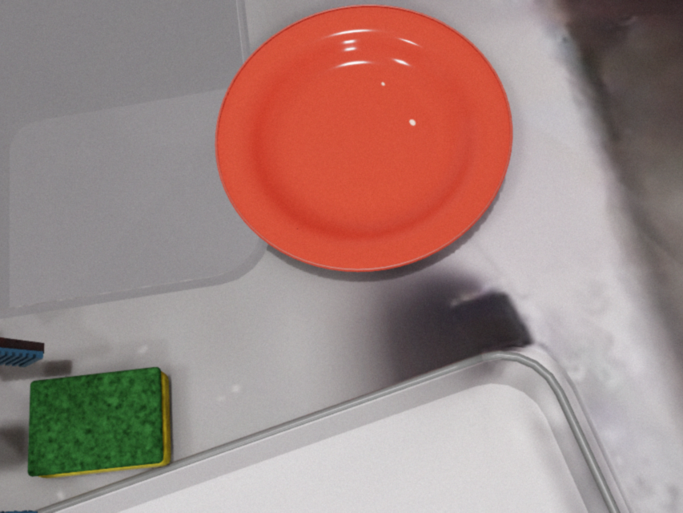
(1) Find the distance between the red plate at (384, 183) and the camera. Give it in m.
Solution: approximately 0.525 m
(2) Find which of pixel (166, 207) and pixel (554, 385) lies farther from the camera.
Solution: pixel (166, 207)
(3) Tell me how far it is between the red plate at (384, 183) and pixel (592, 345). Give it in m.
Solution: approximately 0.161 m
(4) depth from camera for pixel (415, 446)
Give it in m.
Solution: approximately 0.507 m
(5) How far is it from pixel (593, 61) over to pixel (415, 446), in m?
Solution: approximately 0.280 m
(6) From the camera, how far is pixel (593, 61), in m?
Solution: approximately 0.551 m
(7) Give me the range from the camera to pixel (592, 345). Give it in m.
Solution: approximately 0.488 m
